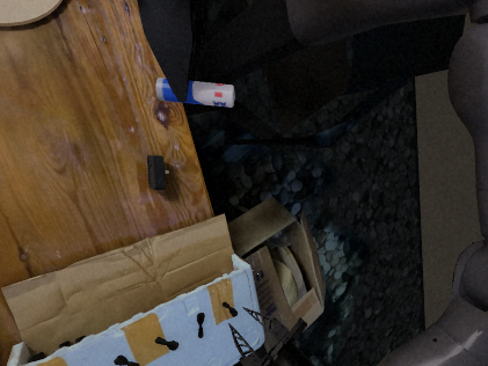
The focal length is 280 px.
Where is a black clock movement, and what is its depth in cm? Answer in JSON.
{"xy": [153, 181], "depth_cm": 46.1}
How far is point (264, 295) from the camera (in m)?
0.838
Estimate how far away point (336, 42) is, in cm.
119.3
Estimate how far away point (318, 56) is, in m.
1.149
